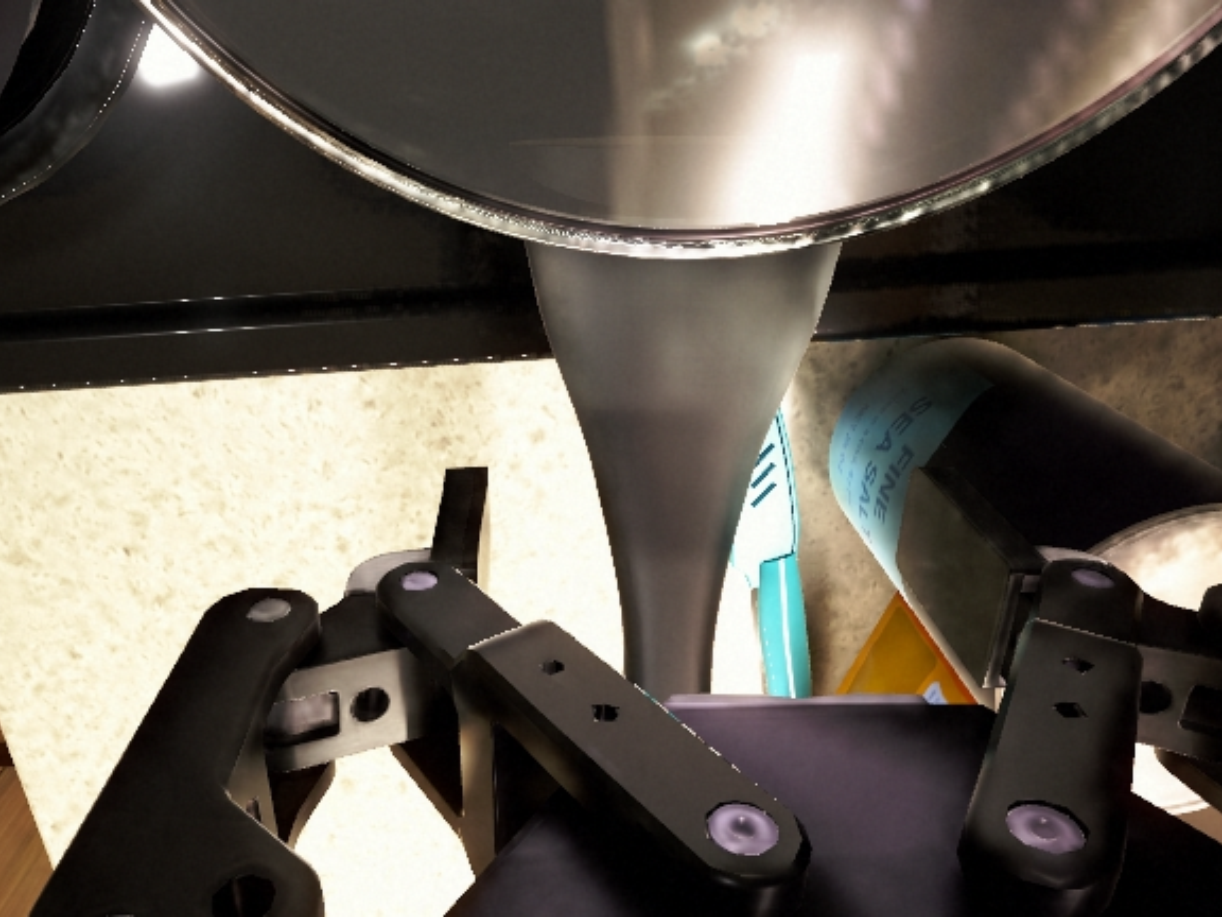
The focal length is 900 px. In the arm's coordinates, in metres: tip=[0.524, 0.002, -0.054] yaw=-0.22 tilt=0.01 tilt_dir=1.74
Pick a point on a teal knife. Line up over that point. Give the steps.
Teal knife: at (783, 586)
Going straight down, the gripper lands at: (669, 445)
Offset right in the image ≈ 0.065 m
Offset up in the image ≈ -0.104 m
Image right, in the arm's axes = (cos(yaw), sin(yaw)) = (cos(-0.22), sin(-0.22)) = (0.976, -0.218)
Image up, in the arm's axes = (-sin(yaw), cos(yaw)) = (0.218, 0.976)
Move = offset right × image right + offset up × image up = 0.065 × (0.976, -0.218) + (-0.104) × (0.218, 0.976) = (0.041, -0.116) m
New position = tip + move = (0.524, 0.002) + (0.041, -0.116) = (0.565, -0.114) m
Length of the move = √(0.041² + (-0.116)²) = 0.123 m
Lined up already (within 0.02 m)? 0.123 ≥ 0.02, so no
